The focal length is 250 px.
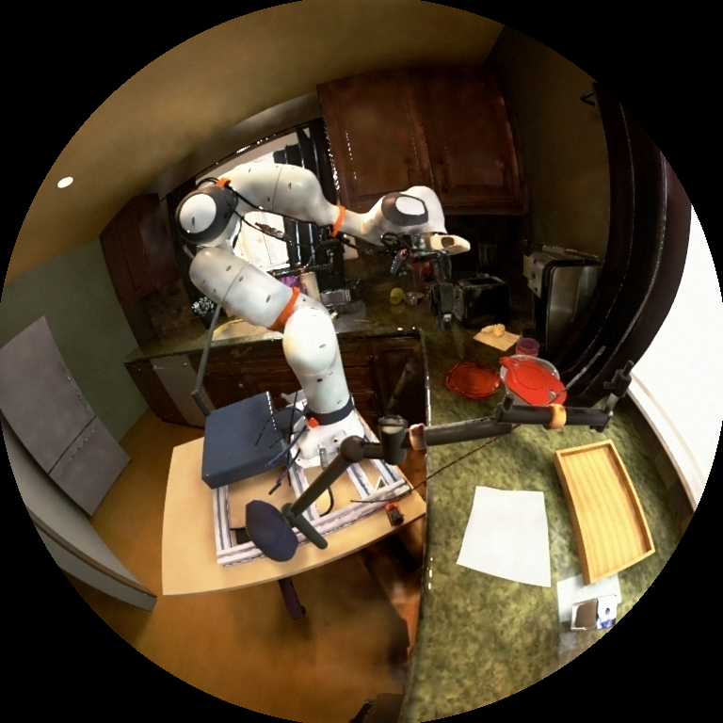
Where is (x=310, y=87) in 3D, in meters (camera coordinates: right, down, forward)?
(-0.319, -1.706, 0.869)

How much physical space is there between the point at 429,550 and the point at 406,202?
26.64 inches

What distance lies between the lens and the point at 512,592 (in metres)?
0.23

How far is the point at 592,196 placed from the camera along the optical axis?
43.6 centimetres

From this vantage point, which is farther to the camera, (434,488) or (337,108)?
(337,108)

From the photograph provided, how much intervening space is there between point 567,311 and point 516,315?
1.448 feet

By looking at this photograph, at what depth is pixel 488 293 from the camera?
0.92 metres

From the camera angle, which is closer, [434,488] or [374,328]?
[434,488]

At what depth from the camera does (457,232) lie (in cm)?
136.1

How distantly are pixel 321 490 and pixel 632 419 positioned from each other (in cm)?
82.8

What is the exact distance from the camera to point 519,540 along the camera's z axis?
0.31 m

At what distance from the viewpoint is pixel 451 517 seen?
0.40m

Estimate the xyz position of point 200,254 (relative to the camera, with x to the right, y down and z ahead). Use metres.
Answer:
(-0.310, -0.205, 0.385)

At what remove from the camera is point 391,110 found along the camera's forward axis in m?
0.79

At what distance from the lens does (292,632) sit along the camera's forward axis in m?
0.68

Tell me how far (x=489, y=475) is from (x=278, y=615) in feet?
4.24
